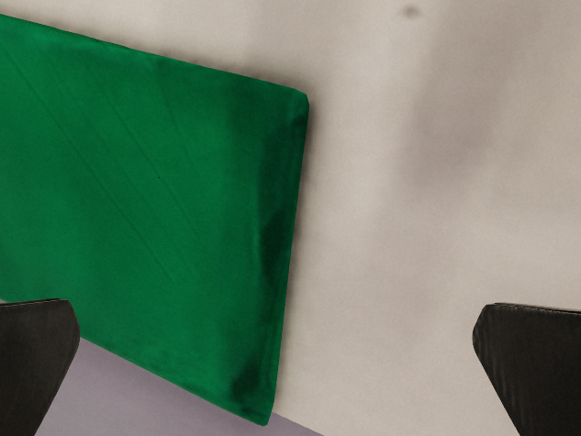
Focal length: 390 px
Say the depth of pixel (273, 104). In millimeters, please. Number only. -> 129
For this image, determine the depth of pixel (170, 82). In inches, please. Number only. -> 5.4
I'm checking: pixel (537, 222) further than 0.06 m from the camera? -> yes
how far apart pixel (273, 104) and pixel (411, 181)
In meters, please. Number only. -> 0.052
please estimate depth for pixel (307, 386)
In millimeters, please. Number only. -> 201
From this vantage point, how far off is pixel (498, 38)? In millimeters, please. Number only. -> 109
